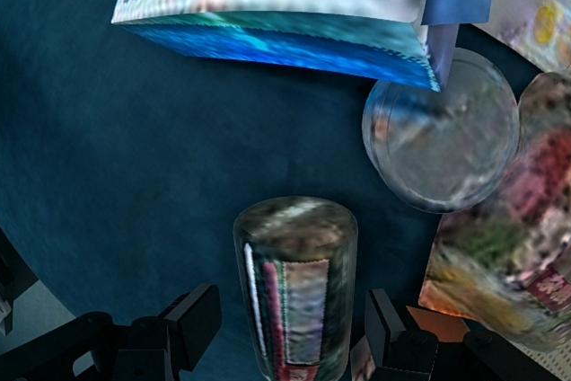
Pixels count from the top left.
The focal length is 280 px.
What left-right shift would put the TCP in line with the spot at (459, 268)?
A: right: 3.1 inches
B: left: 3.1 inches
A

The spot at (83, 115) — left of the gripper or not?
A: Yes
B: No
A

How far are the gripper fingertips from the spot at (210, 368)?
A: 5.4 inches
B: 2.8 inches
C: 0.8 inches
D: 1.5 inches
A

Please tell me how far I should go up or down in the gripper's own frame to center on the spot at (459, 268).
Up: 0.5 inches

What advance is still needed to bring the fingertips level with the spot at (83, 115)?
0.5 inches

How far is the spot at (459, 268) beyond where the jaws currently end, along the gripper axis?
A: 0.8 inches
B: 0.4 inches
B

